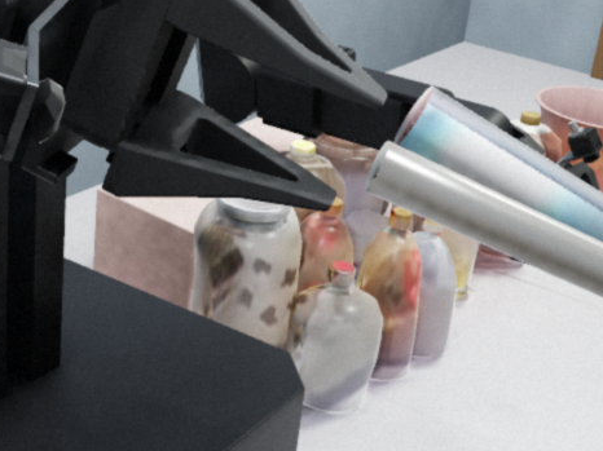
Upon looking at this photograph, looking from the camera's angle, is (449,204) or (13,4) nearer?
(13,4)

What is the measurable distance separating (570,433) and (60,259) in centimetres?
95.4

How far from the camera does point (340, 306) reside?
71.37 inches

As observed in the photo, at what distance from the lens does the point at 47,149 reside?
1.287 feet

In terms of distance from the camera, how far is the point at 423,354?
6.785ft

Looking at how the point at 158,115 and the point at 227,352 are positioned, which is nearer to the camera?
the point at 158,115

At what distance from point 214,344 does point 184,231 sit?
0.512m

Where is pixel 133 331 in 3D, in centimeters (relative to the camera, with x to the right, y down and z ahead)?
(-22.7, 14.3, 154.5)

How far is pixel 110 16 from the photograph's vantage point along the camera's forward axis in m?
0.368

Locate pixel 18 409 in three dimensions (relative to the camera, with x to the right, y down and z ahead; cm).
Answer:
(-33.4, 21.7, 135.3)

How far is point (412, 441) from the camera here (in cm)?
182.5

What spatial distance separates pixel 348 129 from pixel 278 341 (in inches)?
25.06

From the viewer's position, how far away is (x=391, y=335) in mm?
1948

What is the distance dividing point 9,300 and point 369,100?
107.5 cm

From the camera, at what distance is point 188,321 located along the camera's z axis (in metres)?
1.587

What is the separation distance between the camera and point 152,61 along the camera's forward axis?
0.375m

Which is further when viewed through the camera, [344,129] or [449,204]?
[344,129]
